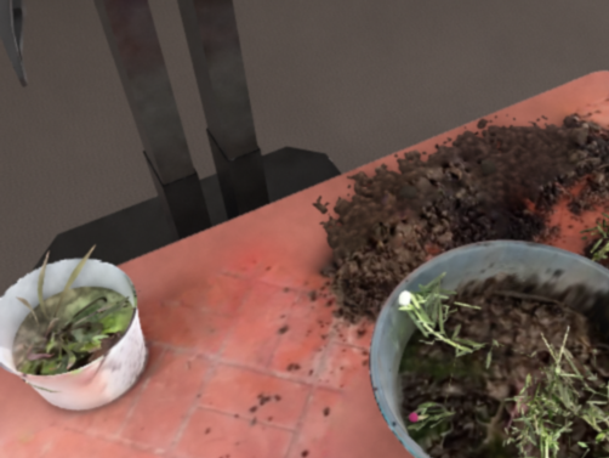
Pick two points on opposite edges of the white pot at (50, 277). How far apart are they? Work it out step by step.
Physical size: about 12.9 cm
Edge pixels: (58, 261), (80, 409)
Size in pixels = sqrt((80 - 58)^2 + (409 - 261)^2) = 150 px
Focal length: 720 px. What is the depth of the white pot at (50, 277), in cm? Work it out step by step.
Depth = focal length * physical size / size in pixels = 720 * 12.9 / 150 = 61.9 cm
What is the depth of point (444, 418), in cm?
53.5
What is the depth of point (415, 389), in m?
0.567
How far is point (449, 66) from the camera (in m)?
2.101
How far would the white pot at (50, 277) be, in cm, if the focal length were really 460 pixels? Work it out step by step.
Depth = focal length * physical size / size in pixels = 460 * 12.9 / 150 = 39.6 cm
